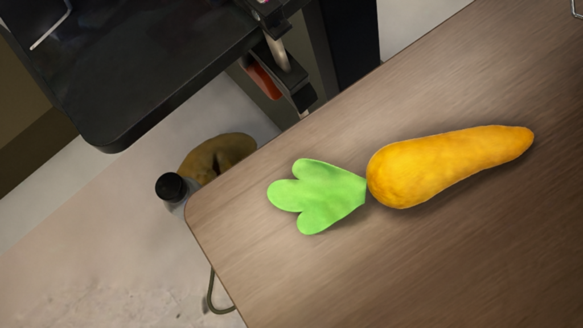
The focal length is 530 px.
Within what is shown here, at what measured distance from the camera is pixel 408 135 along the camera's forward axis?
363mm

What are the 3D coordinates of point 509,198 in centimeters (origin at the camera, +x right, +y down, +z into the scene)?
(13.8, 2.2, 33.7)

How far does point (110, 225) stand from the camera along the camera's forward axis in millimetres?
1175

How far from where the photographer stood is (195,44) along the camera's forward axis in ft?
1.358

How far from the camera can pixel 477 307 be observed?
31.9 cm

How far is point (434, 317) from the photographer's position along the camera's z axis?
321mm

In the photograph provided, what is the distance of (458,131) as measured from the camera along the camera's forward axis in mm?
333

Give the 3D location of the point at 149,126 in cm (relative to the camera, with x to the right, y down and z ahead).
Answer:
(-11.0, -2.9, 41.1)

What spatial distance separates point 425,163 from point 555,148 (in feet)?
0.307

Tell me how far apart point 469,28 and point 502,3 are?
0.031 m

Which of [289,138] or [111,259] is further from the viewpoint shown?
[111,259]

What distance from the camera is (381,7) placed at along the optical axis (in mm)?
1234

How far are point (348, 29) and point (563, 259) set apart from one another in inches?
16.46

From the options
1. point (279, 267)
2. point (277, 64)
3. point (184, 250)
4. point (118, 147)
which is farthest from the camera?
point (184, 250)

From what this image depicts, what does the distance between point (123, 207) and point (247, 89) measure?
0.383 metres

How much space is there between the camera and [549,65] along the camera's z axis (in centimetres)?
36.1

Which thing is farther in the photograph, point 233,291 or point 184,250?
point 184,250
